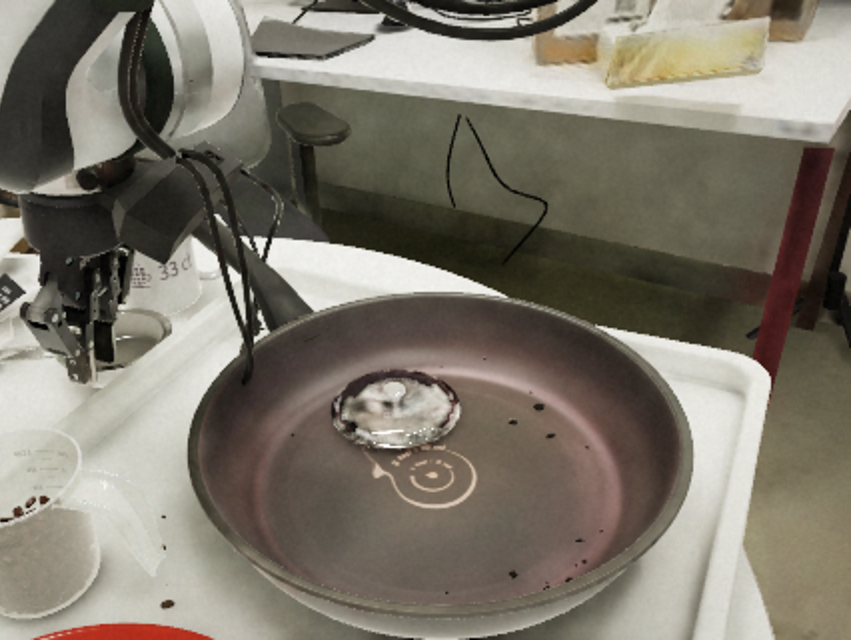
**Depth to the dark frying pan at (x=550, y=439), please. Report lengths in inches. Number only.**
21.2

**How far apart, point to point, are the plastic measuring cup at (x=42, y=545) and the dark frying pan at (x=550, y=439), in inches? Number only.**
13.2

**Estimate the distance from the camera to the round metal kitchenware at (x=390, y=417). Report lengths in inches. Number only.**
21.8

